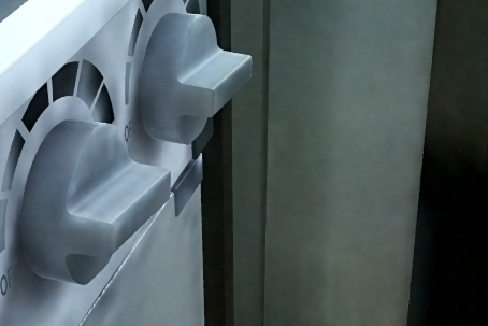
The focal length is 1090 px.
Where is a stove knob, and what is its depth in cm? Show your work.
Position in the image: (69, 216)
Endpoints: (34, 157), (124, 242)
Span in pixels = sqrt((124 - 34)**2 + (242 - 157)**2) = 124 px
Real span ~ 2.8 cm
Distance from the camera = focal length * real span / span in pixels = 1090 * 2.8 / 124 = 24.6 cm
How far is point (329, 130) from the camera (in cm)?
79.9
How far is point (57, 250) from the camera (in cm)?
24.6
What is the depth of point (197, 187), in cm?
38.6
